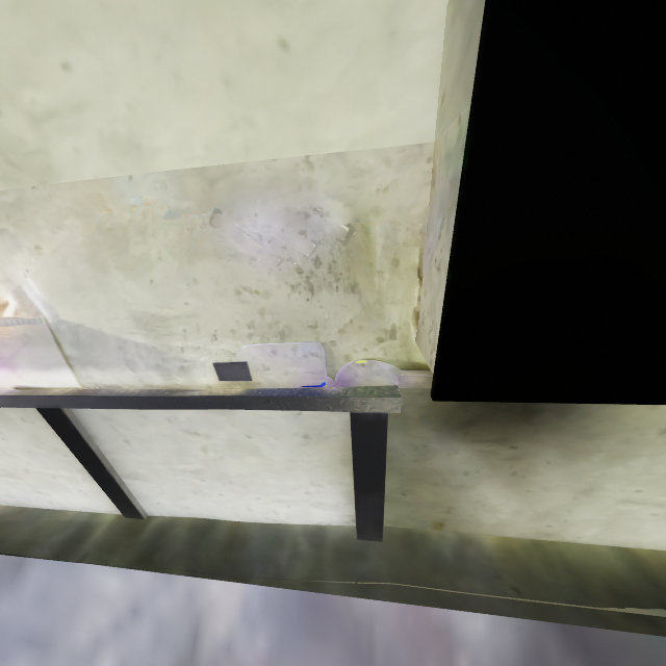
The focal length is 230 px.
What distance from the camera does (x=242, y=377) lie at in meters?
0.736

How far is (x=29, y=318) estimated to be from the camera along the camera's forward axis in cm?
71.5

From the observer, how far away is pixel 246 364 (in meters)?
0.713

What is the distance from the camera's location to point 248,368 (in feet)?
2.362

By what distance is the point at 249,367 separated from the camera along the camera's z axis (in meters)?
0.724

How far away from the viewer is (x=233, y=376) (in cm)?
73.8

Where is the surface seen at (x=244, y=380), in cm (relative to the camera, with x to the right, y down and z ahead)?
(-29.2, 15.5, 74.1)

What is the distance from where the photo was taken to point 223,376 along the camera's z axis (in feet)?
2.435

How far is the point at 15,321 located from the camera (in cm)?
72.1

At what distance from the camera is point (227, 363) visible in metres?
0.718
